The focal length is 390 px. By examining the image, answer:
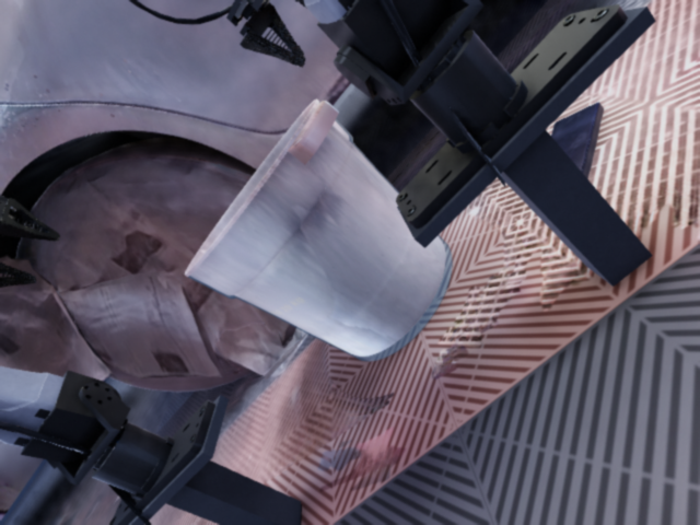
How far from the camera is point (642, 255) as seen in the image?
1.173 ft

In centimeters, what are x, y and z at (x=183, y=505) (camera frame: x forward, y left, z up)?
(47.4, 20.1, -29.3)

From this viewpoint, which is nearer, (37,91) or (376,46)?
(376,46)

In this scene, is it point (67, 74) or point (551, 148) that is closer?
point (551, 148)

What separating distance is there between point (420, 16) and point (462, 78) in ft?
0.17

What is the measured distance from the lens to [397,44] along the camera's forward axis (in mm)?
277

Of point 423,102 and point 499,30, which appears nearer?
point 423,102

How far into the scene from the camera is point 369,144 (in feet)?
5.10

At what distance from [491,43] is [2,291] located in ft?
4.40

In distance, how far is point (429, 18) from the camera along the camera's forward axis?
0.28m

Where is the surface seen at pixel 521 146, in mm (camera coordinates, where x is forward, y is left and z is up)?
(286, -124, 85)

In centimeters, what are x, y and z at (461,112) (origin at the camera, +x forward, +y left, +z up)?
(28.5, -8.0, 10.9)

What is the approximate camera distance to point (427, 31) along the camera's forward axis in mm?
285

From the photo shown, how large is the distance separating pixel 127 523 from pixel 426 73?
0.57 m

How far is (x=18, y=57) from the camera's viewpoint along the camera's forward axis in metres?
0.66

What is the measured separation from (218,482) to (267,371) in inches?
18.42

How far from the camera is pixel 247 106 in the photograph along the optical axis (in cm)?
73.1

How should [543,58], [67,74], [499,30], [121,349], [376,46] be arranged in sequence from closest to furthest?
[376,46] → [543,58] → [67,74] → [121,349] → [499,30]

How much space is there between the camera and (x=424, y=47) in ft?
0.99

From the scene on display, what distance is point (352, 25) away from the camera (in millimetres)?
262

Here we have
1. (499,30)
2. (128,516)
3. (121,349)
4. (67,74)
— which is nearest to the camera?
(128,516)

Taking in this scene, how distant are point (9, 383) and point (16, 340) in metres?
0.62

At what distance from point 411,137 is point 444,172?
0.90m
